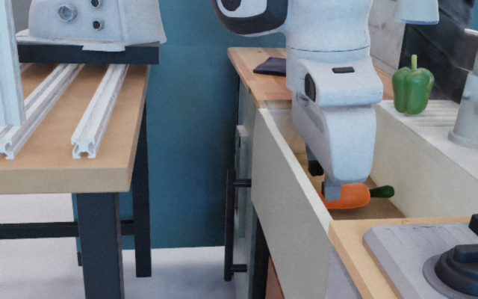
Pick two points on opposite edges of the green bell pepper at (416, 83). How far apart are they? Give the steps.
Actual span ~ 5.8 cm
Endpoints: (394, 106), (429, 71)
Span in pixels = sqrt((429 - 394)**2 + (106 - 71)**2) = 49 px
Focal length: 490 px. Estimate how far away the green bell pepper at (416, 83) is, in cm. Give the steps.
Depth = focal length * actual span / span in pixels = 490 * 5.8 / 49 = 58.0 cm
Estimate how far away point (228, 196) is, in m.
0.763
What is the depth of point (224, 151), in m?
1.115
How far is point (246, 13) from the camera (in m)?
0.510
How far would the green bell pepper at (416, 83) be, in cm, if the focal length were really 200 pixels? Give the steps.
Depth = focal length * actual span / span in pixels = 200 * 5.8 / 49 = 23.7 cm
